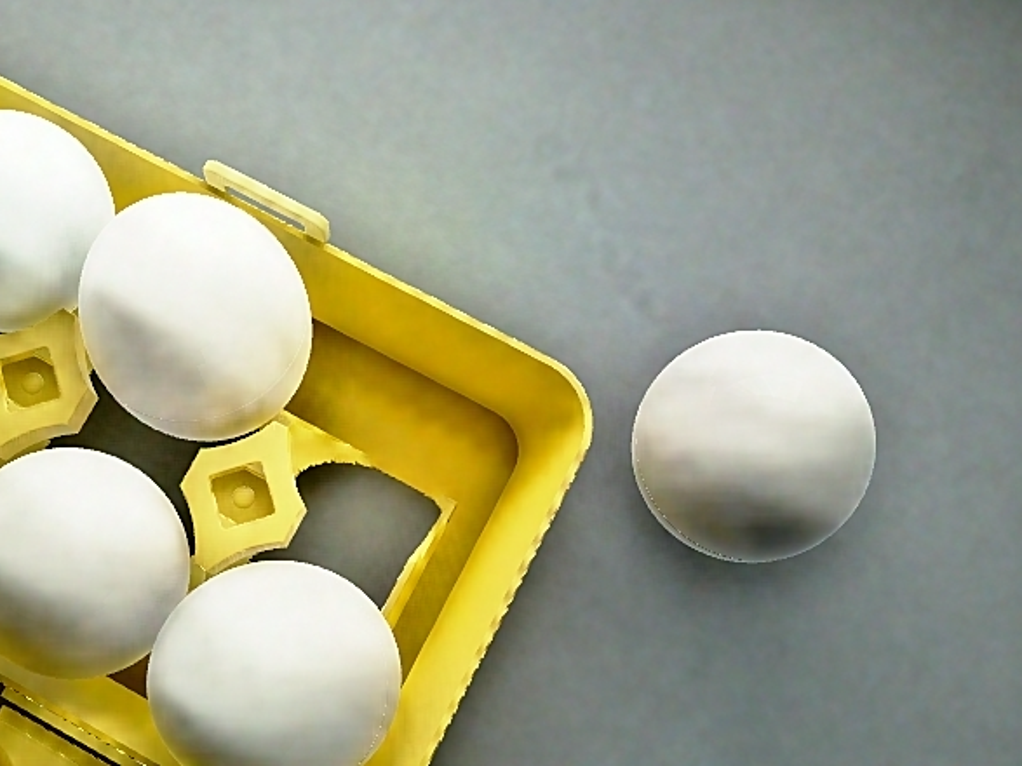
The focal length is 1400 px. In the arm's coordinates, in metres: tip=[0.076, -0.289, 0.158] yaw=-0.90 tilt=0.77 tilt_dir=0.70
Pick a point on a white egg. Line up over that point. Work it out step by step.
White egg: pixel (168, 263)
Spot straight below the gripper: (398, 577)
Offset right in the image: about -0.037 m
Offset up in the image: about 0.046 m
Image right, in the arm's axes = (cos(yaw), sin(yaw)) = (cos(-0.90), sin(-0.90)) = (0.622, -0.783)
Image up, in the arm's axes = (-sin(yaw), cos(yaw)) = (0.783, 0.622)
Move = offset right * image right + offset up * image up = -0.037 * (0.622, -0.783) + 0.046 * (0.783, 0.622) = (0.013, 0.058) m
New position = tip + move = (0.076, -0.289) + (0.013, 0.058) = (0.089, -0.231) m
Distance to move = sqrt(0.013^2 + 0.058^2) = 0.059 m
Lined up before moving (within 0.02 m)? 0.059 >= 0.02, so no
